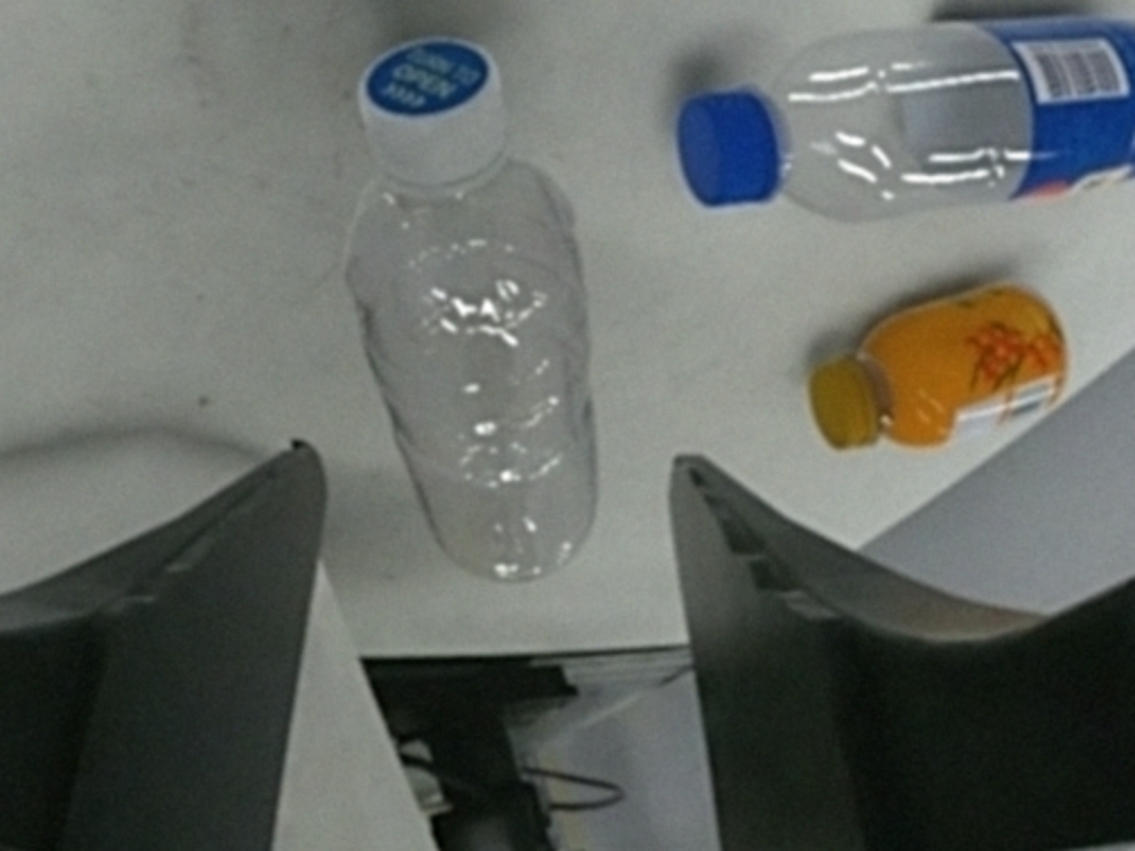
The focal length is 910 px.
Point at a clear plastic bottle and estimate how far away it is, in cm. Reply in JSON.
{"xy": [513, 303], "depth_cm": 20.7}
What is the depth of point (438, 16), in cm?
20.6
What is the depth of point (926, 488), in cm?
63.0
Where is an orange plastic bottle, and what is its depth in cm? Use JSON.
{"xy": [971, 357], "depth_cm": 35.4}
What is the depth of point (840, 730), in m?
0.067
